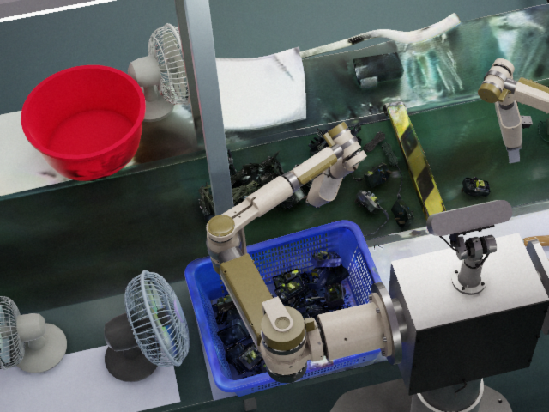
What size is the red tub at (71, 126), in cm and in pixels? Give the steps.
Physical size ≈ 34.9 cm
Opposite edges: (45, 161), (130, 76)
Size in pixels = sqrt((130 - 45)^2 + (161 - 76)^2) = 120 px
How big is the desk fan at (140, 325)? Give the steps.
Physical size ≈ 19.9 cm
Opposite edges: (105, 339), (182, 309)
Size in pixels = sqrt((182 - 105)^2 + (339 - 309)^2) = 83 px
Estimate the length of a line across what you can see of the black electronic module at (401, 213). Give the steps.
Physical size ≈ 7.3 cm
Opposite edges: (394, 204), (410, 224)
Size in pixels = sqrt((410 - 394)^2 + (224 - 204)^2) = 26 px
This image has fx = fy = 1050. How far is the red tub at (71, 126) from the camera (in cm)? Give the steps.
Depth = focal length * physical size / size in pixels = 1050 * 34.9 / 120 = 305.4 cm
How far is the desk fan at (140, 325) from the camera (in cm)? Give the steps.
Depth = focal length * physical size / size in pixels = 1050 * 19.9 / 83 = 251.7 cm
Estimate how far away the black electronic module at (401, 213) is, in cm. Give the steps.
Depth = focal length * physical size / size in pixels = 1050 * 7.3 / 26 = 294.8 cm
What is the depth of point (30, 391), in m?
2.628
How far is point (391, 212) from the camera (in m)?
2.922
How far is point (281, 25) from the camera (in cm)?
448.9
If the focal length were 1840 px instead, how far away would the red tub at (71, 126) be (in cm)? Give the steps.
Depth = focal length * physical size / size in pixels = 1840 * 34.9 / 120 = 535.1 cm
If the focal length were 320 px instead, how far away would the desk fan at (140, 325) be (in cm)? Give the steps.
Depth = focal length * physical size / size in pixels = 320 * 19.9 / 83 = 76.7 cm
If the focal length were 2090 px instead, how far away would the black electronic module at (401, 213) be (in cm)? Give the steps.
Depth = focal length * physical size / size in pixels = 2090 * 7.3 / 26 = 586.8 cm
